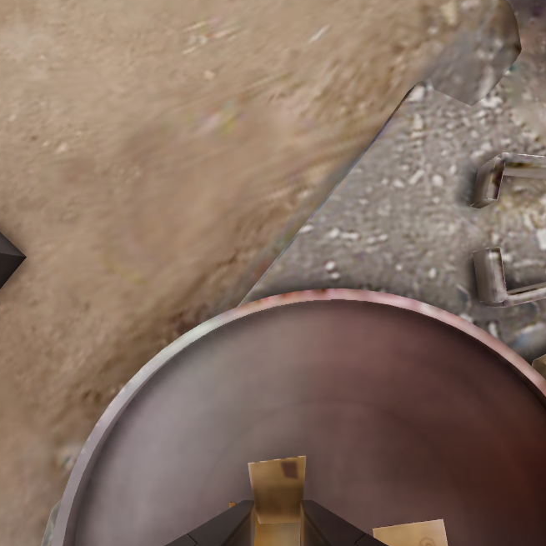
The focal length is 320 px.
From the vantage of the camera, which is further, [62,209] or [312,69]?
[62,209]

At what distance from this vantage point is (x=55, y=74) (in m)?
0.24

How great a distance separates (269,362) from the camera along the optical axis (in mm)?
124

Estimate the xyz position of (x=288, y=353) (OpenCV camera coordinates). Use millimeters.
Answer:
(6, 31, 124)

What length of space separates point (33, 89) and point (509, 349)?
0.33m

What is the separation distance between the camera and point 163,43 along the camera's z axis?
0.775ft

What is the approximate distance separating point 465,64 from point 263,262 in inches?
5.19

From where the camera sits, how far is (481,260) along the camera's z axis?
0.436 feet

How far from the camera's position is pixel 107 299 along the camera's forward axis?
0.19 metres

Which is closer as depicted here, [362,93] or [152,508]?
[152,508]

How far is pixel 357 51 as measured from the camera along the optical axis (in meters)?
0.16

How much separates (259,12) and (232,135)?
3.68 inches

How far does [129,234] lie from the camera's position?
0.642 feet

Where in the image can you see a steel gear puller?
(505, 165)

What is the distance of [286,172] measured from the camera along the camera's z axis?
17.3 centimetres

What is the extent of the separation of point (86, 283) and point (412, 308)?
7.15 inches

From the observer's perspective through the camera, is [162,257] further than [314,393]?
Yes

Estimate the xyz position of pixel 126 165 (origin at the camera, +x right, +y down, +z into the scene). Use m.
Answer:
(-0.094, -0.069, 0.209)
